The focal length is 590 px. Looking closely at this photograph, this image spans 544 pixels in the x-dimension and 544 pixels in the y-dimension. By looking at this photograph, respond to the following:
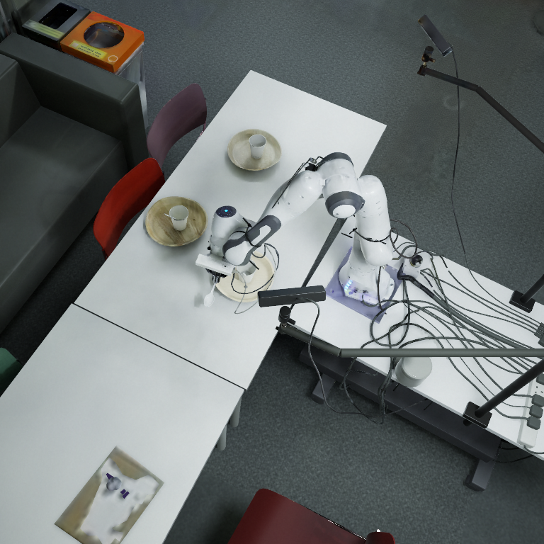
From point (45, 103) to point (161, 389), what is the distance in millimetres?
1888

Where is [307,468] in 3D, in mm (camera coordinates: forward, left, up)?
(2737, -163, -916)

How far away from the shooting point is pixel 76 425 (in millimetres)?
2028

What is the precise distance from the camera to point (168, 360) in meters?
2.171

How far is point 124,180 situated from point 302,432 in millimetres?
1434

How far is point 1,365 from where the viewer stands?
2.185 meters

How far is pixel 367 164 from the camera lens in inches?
145.53

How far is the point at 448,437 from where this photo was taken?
105.25 inches

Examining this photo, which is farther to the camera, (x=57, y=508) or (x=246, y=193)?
(x=246, y=193)

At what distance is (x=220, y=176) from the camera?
103.26 inches

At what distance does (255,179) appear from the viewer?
2.629 metres

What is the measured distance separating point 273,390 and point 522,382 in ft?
4.499

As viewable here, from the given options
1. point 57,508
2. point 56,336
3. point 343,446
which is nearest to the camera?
point 57,508

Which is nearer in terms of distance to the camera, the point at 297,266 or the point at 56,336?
the point at 56,336

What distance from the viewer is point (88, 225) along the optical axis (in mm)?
3300

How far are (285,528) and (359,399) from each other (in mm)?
887

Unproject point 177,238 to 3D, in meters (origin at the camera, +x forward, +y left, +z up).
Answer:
(2.435, 0.392, 0.139)
